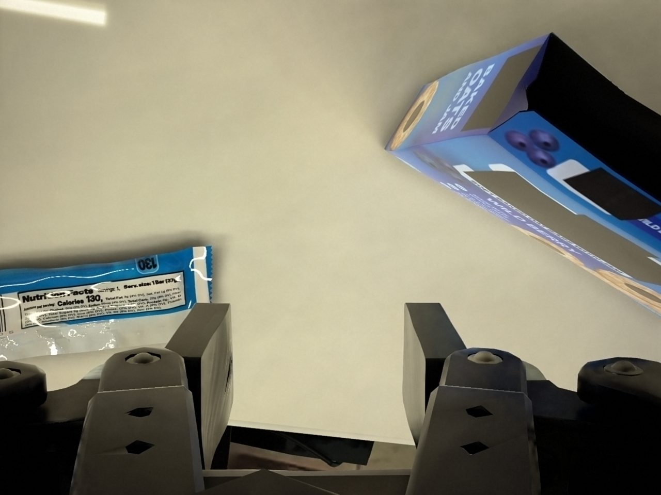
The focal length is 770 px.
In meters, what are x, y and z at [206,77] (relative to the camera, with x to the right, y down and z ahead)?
(-0.059, -0.081, 0.368)

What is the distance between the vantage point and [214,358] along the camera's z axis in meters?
0.135

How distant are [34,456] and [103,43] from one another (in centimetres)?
29.0

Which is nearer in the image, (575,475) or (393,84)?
(575,475)

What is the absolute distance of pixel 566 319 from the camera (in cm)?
40.9

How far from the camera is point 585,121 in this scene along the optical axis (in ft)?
0.941

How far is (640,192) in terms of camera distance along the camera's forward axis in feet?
0.719

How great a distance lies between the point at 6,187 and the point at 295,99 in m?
0.145

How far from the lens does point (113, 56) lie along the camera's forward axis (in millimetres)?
362

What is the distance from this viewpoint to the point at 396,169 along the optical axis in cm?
38.5

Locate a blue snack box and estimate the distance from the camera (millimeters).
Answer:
[555, 138], 217 millimeters

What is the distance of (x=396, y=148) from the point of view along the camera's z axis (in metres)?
0.352

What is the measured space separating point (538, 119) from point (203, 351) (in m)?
0.129

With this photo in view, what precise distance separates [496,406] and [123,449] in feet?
0.132

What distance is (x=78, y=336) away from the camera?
0.365 metres

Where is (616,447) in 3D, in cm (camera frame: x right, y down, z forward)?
(3.8, 2.7, 10.4)

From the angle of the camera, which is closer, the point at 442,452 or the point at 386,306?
the point at 442,452
